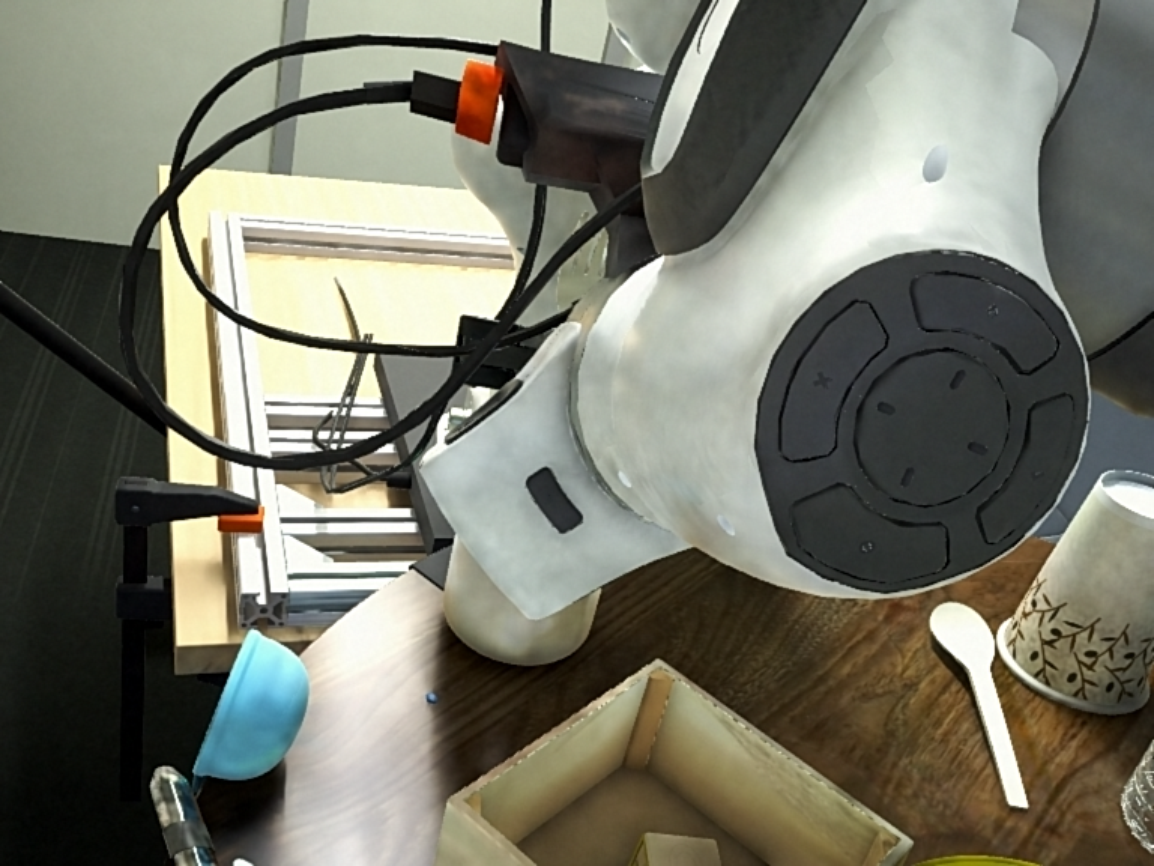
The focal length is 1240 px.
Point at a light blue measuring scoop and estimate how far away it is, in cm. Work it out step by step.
Position in the image: (263, 681)
Endpoints: (233, 780), (286, 648)
Size in pixels = √((286 − 233)² + (780 − 648)²) = 142 px
Real size ≈ 5.6 cm
Depth = focal length × real size ÷ size in pixels = 1240 × 5.6 ÷ 142 = 48.9 cm
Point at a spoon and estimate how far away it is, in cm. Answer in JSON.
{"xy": [953, 621], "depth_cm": 72.5}
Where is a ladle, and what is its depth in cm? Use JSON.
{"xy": [194, 838], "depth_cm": 48.2}
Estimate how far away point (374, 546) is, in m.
1.078
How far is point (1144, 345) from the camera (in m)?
0.307
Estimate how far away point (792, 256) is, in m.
0.250
